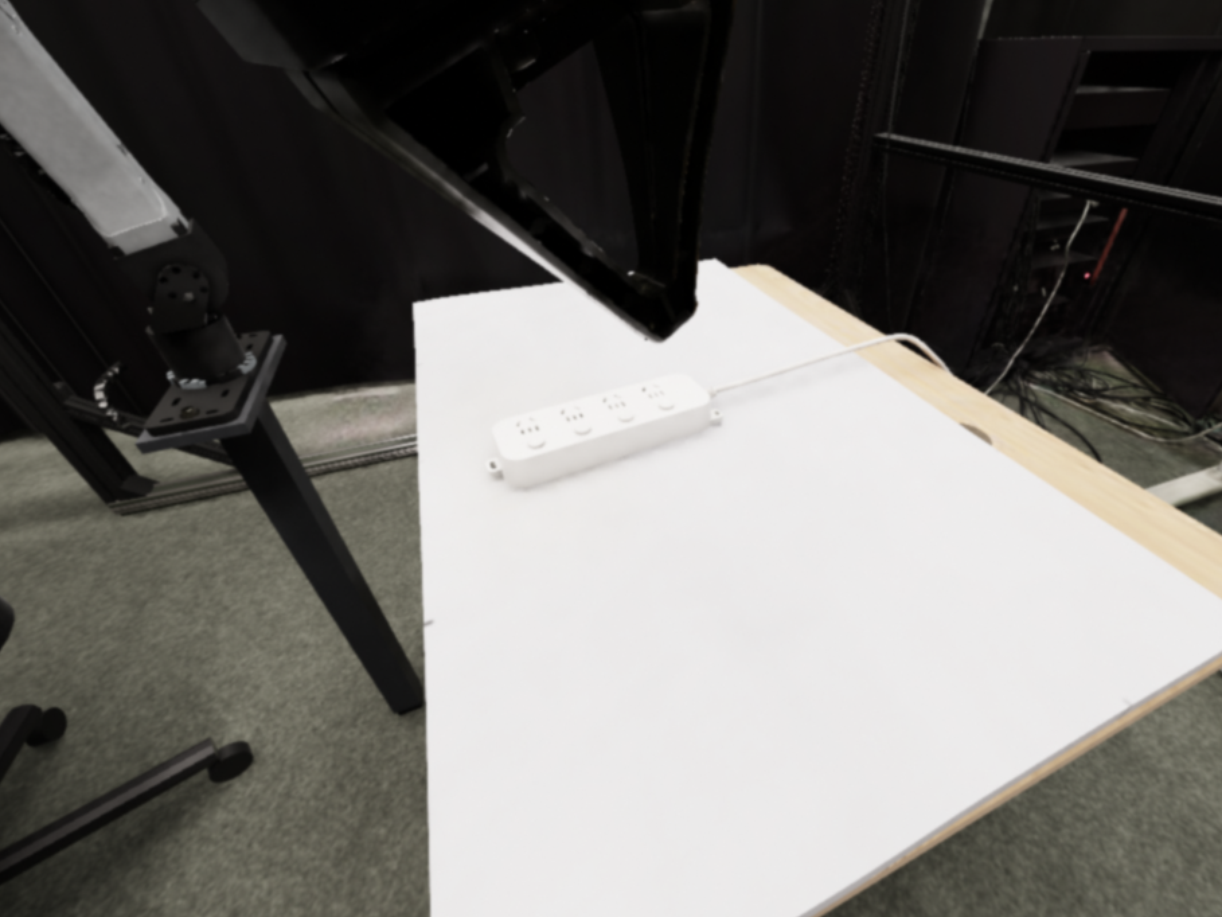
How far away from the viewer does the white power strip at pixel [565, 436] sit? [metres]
about 0.461 meters
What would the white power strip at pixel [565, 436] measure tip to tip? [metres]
about 0.213 meters
